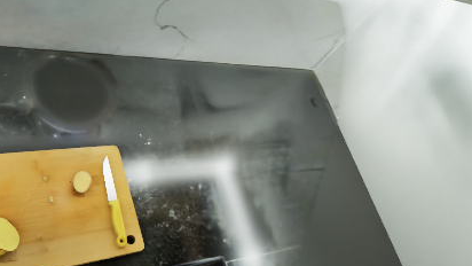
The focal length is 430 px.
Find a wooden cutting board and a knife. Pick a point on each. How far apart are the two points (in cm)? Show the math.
Wooden cutting board: at (47, 227), depth ≈ 80.2 cm
Knife: at (118, 229), depth ≈ 85.0 cm
Difference in the image plane ≈ 12.4 cm
Depth difference = 85.0 − 80.2 = 4.8 cm
Total distance = √(difference in the image plane² + depth difference²) = √(12.4² + 4.8²) = 13.3 cm
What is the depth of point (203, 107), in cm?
114.1
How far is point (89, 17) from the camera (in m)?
0.949
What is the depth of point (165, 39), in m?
1.088
